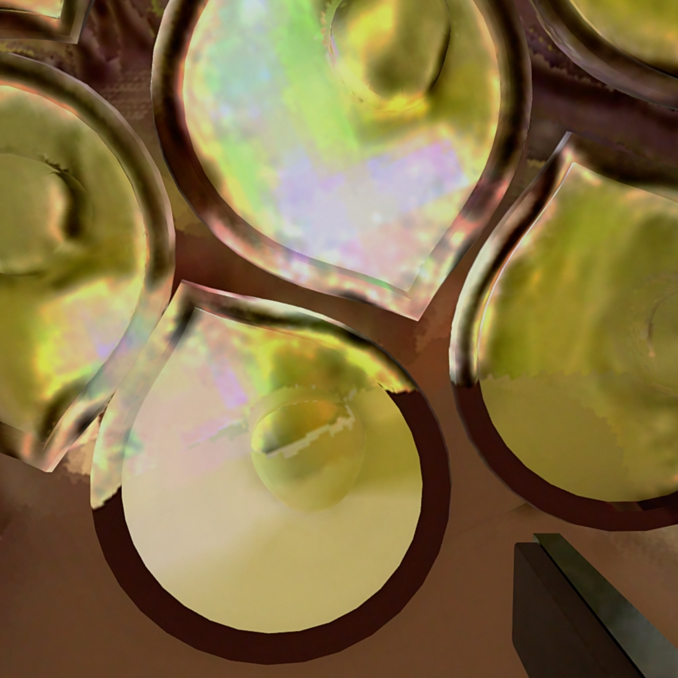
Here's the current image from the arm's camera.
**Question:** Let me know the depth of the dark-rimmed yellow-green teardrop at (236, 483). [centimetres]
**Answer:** 12.2 cm

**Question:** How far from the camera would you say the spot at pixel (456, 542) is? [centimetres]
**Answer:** 14.7 cm

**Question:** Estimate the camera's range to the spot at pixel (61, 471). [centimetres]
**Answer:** 14.6 cm

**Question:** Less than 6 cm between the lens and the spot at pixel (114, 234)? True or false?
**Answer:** false

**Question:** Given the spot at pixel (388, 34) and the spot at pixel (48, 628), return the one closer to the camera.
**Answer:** the spot at pixel (388, 34)

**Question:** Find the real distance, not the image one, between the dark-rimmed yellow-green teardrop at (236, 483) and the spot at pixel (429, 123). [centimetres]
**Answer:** 7.8 cm

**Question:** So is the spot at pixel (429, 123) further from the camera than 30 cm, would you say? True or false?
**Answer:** false

